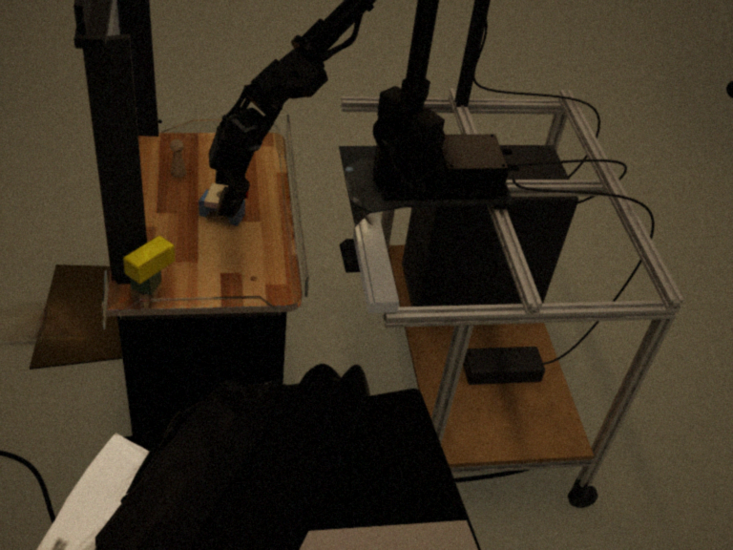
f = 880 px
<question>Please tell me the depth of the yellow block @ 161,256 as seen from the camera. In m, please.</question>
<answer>1.11 m</answer>
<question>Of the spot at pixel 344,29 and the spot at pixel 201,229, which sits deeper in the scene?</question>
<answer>the spot at pixel 201,229</answer>
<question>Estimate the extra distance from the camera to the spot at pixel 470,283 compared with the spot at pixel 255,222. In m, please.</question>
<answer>0.34 m</answer>
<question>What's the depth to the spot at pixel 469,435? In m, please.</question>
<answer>1.51 m</answer>
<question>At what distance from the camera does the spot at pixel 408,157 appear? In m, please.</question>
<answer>1.26 m</answer>
